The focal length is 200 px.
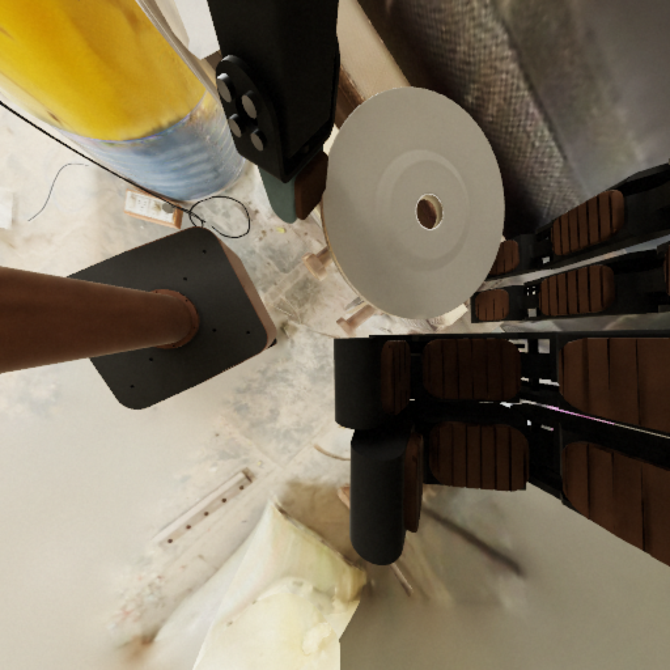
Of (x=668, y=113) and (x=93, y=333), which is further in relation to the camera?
(x=93, y=333)

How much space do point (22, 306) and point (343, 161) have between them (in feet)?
1.490

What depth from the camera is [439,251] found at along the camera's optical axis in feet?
0.330

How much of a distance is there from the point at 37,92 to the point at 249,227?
537mm

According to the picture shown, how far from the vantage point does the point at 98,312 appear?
0.355 metres

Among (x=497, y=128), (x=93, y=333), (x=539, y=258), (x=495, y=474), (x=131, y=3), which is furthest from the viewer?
(x=131, y=3)

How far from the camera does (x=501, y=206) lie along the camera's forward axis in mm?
110

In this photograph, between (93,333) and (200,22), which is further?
(93,333)

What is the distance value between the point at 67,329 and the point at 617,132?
2.011 feet

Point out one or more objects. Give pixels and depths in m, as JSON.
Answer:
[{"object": "grey grinding disc", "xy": [374, 233], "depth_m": 0.093}, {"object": "off-white perforated strip", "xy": [178, 528], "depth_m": 0.953}]

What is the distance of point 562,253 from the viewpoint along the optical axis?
0.089 metres

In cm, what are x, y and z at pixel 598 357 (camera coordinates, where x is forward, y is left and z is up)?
(4.4, -5.9, -0.5)

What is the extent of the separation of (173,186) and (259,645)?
1.653 meters

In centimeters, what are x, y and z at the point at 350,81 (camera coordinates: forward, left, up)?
(14.9, -1.1, 19.3)

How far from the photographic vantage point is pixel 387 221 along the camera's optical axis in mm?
92

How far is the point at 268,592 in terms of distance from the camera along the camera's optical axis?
82.2cm

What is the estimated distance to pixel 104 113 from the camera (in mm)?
491

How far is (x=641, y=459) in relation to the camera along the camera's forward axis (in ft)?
0.131
